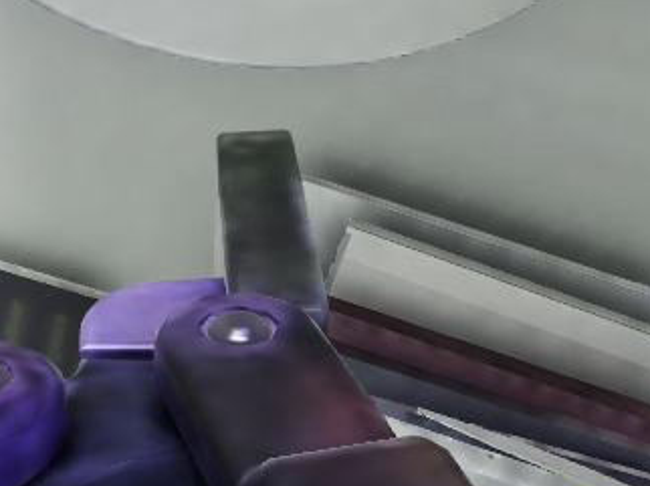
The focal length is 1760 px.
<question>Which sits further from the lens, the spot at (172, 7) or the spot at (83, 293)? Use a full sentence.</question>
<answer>Given the spot at (83, 293) and the spot at (172, 7), the farther one from the lens is the spot at (83, 293).</answer>
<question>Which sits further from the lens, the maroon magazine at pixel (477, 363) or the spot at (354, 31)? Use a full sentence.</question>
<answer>Given the spot at (354, 31) and the maroon magazine at pixel (477, 363), the farther one from the lens is the maroon magazine at pixel (477, 363).</answer>
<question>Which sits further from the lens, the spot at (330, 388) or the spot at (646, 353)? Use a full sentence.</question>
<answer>Given the spot at (646, 353) and the spot at (330, 388), the farther one from the lens is the spot at (646, 353).</answer>
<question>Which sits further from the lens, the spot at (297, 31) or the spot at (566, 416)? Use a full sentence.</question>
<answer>Given the spot at (566, 416) and the spot at (297, 31), the farther one from the lens is the spot at (566, 416).</answer>
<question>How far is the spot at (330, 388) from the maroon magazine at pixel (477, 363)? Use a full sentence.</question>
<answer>In the real scene, the spot at (330, 388) and the maroon magazine at pixel (477, 363) are separated by 30.7 cm, point to point.</answer>
